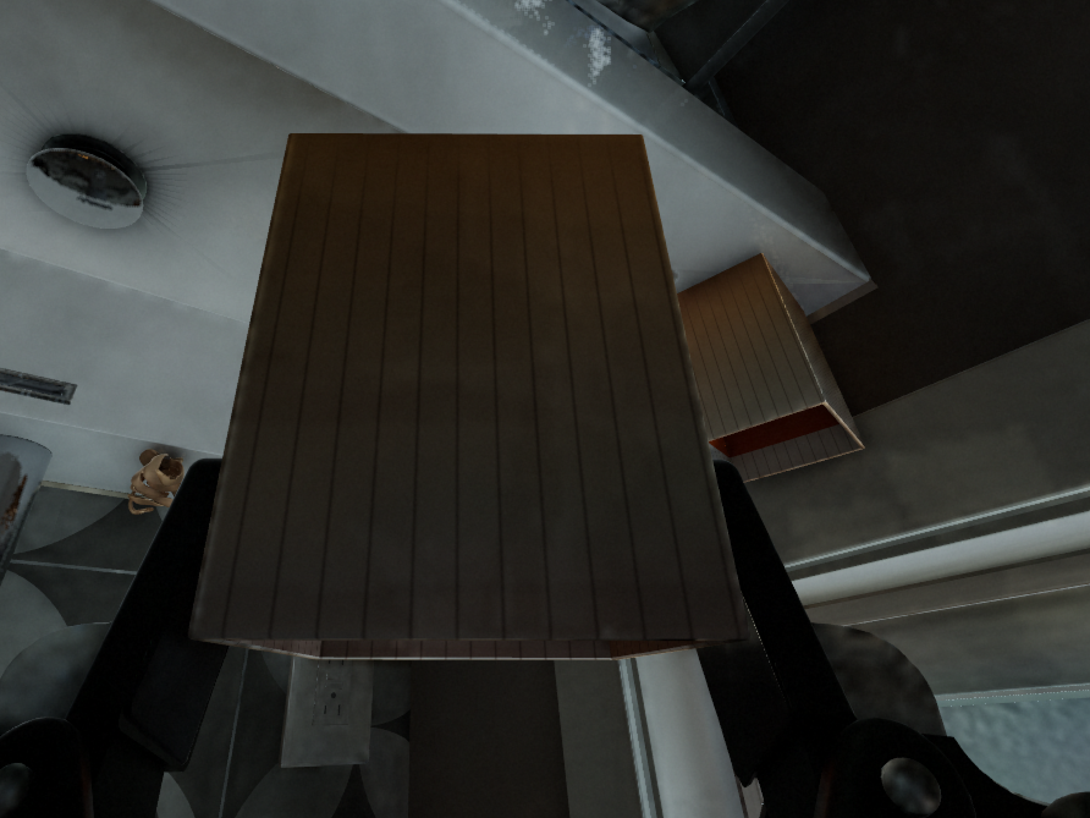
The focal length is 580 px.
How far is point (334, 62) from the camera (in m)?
0.198
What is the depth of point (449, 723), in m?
0.499
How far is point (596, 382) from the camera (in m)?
0.088
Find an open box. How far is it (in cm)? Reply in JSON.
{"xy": [571, 479], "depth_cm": 8.0}
